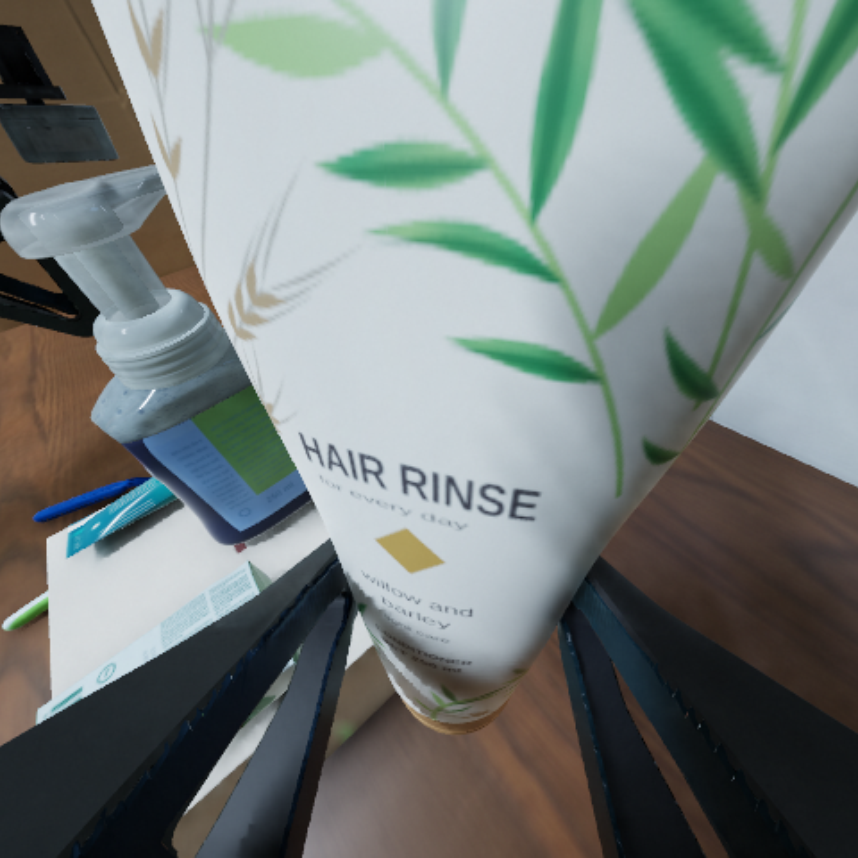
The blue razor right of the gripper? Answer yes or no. no
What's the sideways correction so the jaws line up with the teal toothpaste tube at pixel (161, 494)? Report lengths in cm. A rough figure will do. left 18 cm
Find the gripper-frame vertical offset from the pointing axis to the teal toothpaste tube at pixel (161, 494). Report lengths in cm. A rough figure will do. down 7 cm
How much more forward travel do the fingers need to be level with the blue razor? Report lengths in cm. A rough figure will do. roughly 20 cm
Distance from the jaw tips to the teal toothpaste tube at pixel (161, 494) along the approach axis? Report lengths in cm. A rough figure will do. roughly 10 cm
